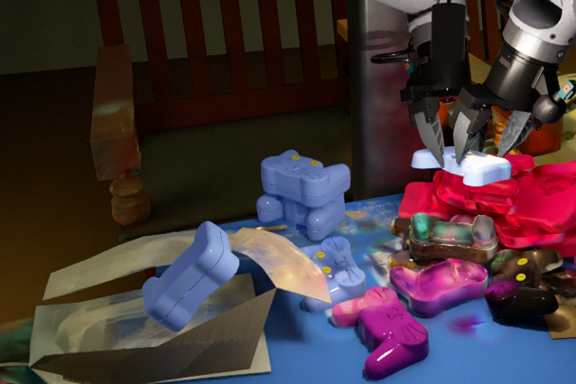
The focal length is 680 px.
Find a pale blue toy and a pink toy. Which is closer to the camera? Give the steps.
Pale blue toy: pixel (494, 169), depth ≈ 80.9 cm
Pink toy: pixel (556, 209), depth ≈ 92.6 cm
Comparison: 80.9 < 92.6
Closer to the camera: pale blue toy
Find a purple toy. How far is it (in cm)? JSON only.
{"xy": [386, 313], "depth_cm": 82.1}
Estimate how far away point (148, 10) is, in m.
1.791
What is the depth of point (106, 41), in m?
1.774
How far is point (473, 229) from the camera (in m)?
0.947
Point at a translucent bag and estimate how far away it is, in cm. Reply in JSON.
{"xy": [60, 333], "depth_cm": 81.8}
